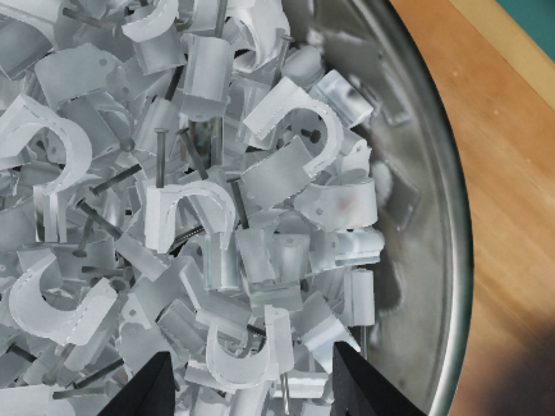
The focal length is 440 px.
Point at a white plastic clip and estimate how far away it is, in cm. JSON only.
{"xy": [256, 368], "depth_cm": 11.8}
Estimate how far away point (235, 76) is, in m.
0.133
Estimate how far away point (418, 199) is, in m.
0.121
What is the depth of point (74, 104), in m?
0.116
